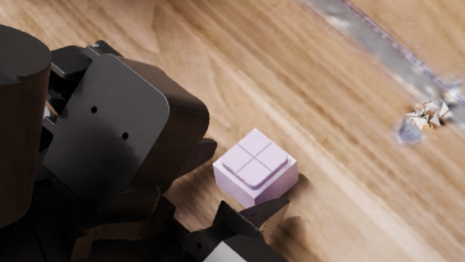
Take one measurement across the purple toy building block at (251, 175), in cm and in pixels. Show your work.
Real size ≈ 3.7 cm
Edges: (232, 195), (279, 148)
Size in pixels = sqrt((279 - 232)^2 + (195 - 148)^2) = 66 px
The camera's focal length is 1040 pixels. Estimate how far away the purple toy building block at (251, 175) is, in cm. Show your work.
Distance = focal length * real size / size in pixels = 1040 * 3.7 / 66 = 58.3 cm
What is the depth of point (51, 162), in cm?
44.3
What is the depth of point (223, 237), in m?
0.47
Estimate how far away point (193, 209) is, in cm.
55.5
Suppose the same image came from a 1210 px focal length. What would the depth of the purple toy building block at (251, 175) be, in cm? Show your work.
Distance = focal length * real size / size in pixels = 1210 * 3.7 / 66 = 67.8 cm
